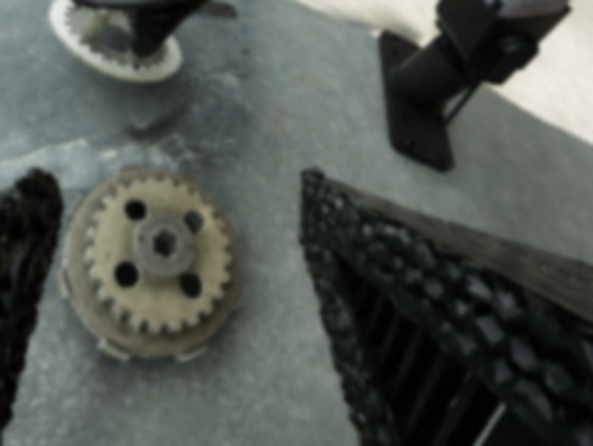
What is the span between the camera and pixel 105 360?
21.3 centimetres

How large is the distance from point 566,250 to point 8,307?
1.796ft

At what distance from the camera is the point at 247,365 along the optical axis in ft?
0.867

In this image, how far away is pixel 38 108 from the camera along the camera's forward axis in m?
0.221

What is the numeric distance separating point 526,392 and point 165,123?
0.278 metres

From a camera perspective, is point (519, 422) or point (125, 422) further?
point (125, 422)

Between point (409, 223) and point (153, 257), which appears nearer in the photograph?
point (409, 223)

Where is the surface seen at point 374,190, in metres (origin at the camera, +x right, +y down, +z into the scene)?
(0.059, -0.039, 0.393)

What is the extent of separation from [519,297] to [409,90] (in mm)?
444

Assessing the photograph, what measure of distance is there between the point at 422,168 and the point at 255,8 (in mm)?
246

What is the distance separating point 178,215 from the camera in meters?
0.237

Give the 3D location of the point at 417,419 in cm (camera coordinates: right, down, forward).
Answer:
(1.5, 2.8, 8.0)

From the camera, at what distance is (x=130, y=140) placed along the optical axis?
0.259 meters

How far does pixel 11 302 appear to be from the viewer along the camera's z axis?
6.9 cm

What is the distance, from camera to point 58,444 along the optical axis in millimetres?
191

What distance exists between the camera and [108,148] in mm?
246

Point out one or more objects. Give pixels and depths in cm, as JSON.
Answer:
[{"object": "round metal clutch component", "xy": [90, 307], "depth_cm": 19.8}, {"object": "clutch hub", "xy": [155, 295], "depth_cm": 21.4}]

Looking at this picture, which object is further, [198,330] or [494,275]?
[198,330]
